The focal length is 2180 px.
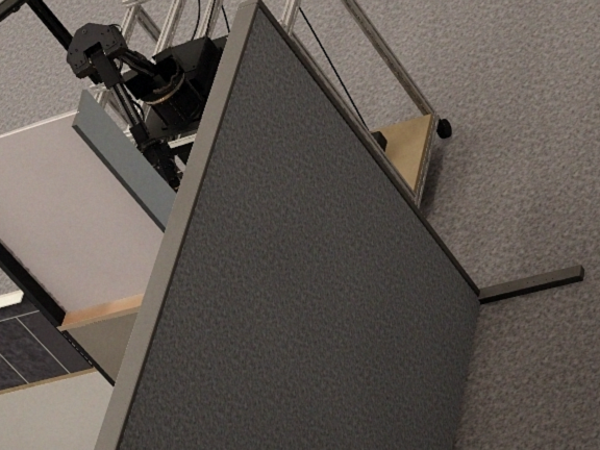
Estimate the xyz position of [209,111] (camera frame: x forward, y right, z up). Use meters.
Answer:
(3.613, -0.149, 0.188)

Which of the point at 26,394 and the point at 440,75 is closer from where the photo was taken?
the point at 26,394

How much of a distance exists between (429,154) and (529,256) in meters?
0.40

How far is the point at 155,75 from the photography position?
4.03 metres

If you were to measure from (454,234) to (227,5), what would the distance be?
1348mm

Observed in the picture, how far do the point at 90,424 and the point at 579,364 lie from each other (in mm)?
916

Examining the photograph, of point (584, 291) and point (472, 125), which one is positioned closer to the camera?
point (584, 291)

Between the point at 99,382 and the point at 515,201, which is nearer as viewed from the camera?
the point at 99,382

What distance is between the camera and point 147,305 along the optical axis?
3.34 meters

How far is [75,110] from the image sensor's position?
3496 millimetres

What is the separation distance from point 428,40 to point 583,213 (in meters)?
0.84

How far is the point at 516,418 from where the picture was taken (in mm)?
3978

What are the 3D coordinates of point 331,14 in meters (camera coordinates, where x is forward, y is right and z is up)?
(5.245, 0.076, 0.508)

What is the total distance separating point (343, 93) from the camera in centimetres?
499.1

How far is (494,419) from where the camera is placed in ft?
13.15

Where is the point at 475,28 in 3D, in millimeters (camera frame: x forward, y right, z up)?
(4879, 393, 440)

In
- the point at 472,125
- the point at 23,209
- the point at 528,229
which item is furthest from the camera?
the point at 472,125

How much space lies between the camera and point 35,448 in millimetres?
4168

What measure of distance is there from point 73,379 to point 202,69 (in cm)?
63.3

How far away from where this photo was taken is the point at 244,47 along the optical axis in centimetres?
369.8

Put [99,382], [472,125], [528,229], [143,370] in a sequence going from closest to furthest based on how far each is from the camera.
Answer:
[143,370], [99,382], [528,229], [472,125]

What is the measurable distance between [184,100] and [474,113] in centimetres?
85.9

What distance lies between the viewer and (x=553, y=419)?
12.877 ft
